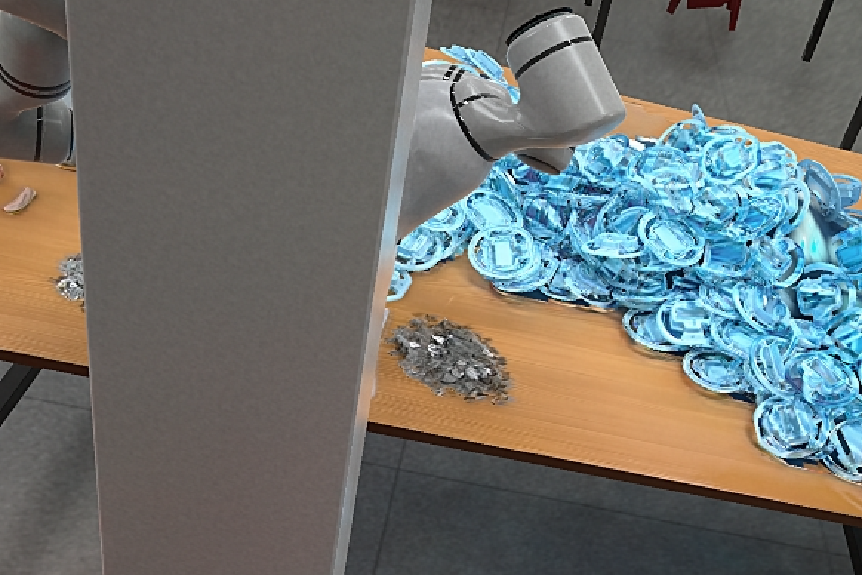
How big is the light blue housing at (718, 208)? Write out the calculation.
True size ≈ 8.4 cm
Opposite edges: (693, 199), (744, 218)
Size in pixels = √((744 - 693)² + (218 - 199)²) = 54 px
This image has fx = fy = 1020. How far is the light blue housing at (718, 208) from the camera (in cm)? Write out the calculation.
Distance = focal length · true size / size in pixels = 1020 · 8.4 / 54 = 158.7 cm
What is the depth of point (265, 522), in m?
0.964
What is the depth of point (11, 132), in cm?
105.6
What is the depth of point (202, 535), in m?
0.977
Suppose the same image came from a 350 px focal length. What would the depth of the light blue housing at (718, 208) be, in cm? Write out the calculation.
Distance = focal length · true size / size in pixels = 350 · 8.4 / 54 = 54.4 cm
